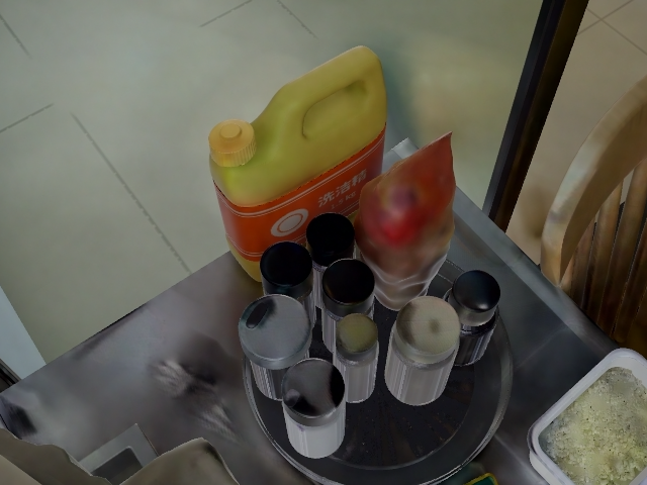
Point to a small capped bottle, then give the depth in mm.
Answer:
[357, 349], 525 mm

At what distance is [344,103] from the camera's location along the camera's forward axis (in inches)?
22.93

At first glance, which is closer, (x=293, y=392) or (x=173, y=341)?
(x=293, y=392)

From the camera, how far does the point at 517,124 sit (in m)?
1.029

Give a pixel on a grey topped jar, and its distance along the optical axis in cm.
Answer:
(263,326), 54.2 cm

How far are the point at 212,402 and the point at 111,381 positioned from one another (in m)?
0.088

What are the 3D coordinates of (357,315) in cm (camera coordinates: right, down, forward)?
(2.4, 5.1, 53.7)

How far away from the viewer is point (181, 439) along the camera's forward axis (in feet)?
2.013

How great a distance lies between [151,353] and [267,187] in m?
0.191

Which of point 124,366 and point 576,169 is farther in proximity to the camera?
point 124,366

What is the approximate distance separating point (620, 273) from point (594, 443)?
316 mm

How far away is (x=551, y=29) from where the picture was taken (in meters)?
0.874

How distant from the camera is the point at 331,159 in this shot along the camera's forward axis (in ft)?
1.913

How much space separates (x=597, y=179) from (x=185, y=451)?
447 millimetres

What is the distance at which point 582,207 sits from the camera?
613 millimetres

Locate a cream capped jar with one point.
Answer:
(412, 360)

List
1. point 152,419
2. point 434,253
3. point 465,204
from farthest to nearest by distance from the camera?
point 465,204 > point 152,419 > point 434,253

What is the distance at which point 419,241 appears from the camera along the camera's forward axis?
558 mm

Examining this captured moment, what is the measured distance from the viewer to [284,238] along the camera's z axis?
0.630m

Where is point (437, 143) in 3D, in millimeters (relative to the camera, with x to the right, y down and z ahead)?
(78, -68, 530)
